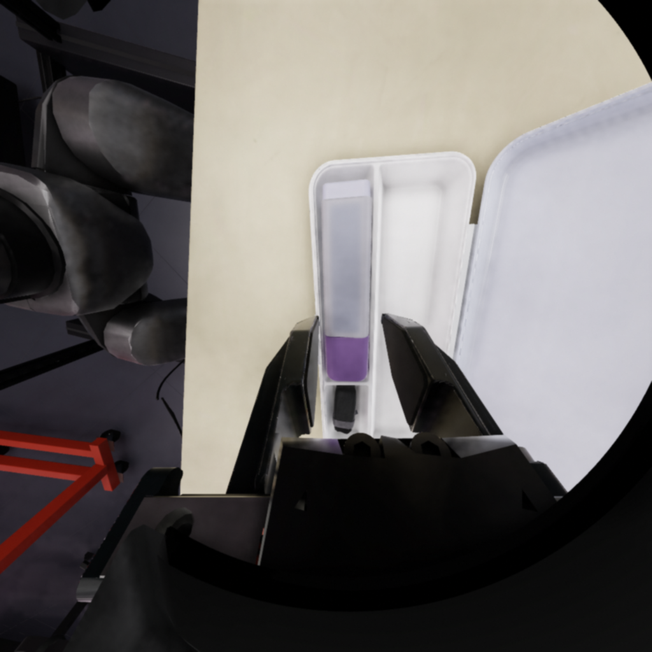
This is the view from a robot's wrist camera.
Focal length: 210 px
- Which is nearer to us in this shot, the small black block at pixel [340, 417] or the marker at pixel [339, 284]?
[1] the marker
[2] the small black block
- 1
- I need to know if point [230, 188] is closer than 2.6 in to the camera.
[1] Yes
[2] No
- 2
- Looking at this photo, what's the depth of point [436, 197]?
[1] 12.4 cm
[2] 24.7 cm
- 1
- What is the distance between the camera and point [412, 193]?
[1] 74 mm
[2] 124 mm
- 2
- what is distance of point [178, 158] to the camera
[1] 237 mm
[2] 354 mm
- 1
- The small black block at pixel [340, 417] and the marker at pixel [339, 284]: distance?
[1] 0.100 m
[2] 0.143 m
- 1
